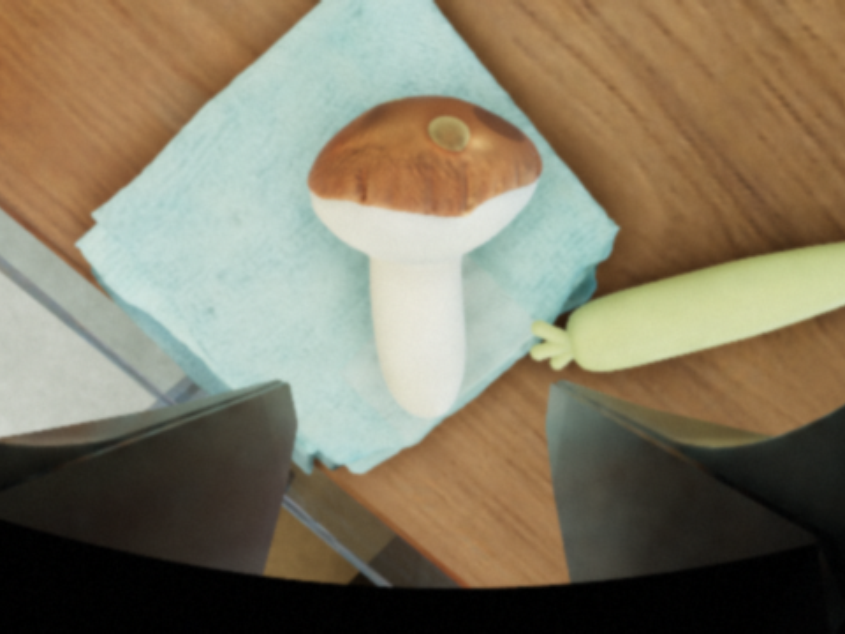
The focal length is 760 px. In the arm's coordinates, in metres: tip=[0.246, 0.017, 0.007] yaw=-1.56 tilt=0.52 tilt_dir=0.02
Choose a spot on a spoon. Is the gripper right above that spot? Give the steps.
Spoon: at (694, 317)
Spot straight below the gripper: (430, 330)
Gap right in the picture ≈ 0.069 m
Gap up in the picture ≈ -0.001 m
Picture right, in the arm's axes = (cos(yaw), sin(yaw)) = (cos(-1.56), sin(-1.56)) = (0.011, -1.000)
Picture up, in the arm's axes = (-sin(yaw), cos(yaw)) = (1.000, 0.011)
Move = gap right · picture right + gap up · picture up = 0.069 · (0.011, -1.000) + (-0.001) · (1.000, 0.011) = (0.000, -0.069) m
Target = tip + move = (0.246, 0.017) + (0.000, -0.069) = (0.246, -0.052) m
Length of the move = √(0.000² + (-0.069)²) = 0.069 m
Lined up (within 0.02 m)? 0.069 ≥ 0.02, so no
